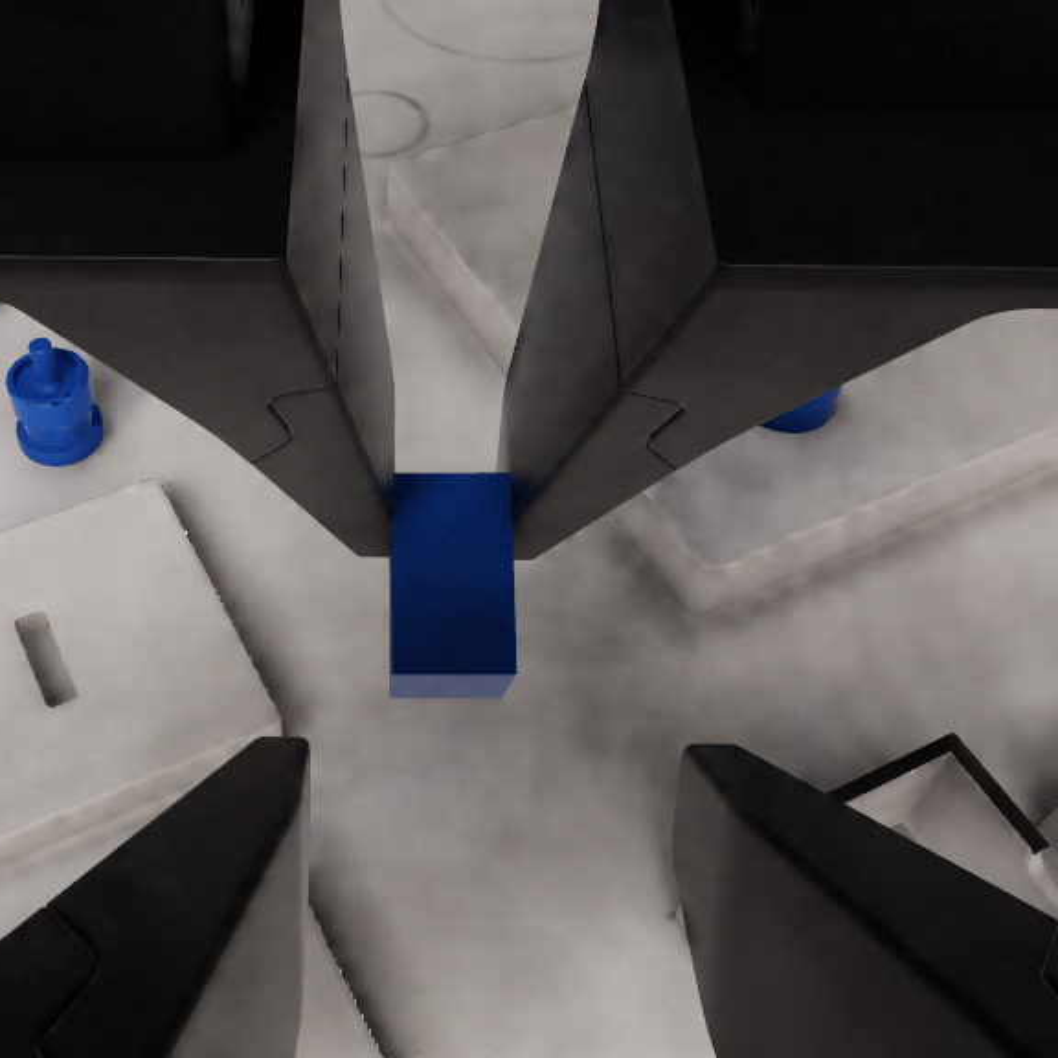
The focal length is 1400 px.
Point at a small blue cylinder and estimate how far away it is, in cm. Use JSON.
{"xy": [68, 419], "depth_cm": 22.6}
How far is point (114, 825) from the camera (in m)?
0.19
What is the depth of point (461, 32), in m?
0.31
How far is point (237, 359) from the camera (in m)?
0.10
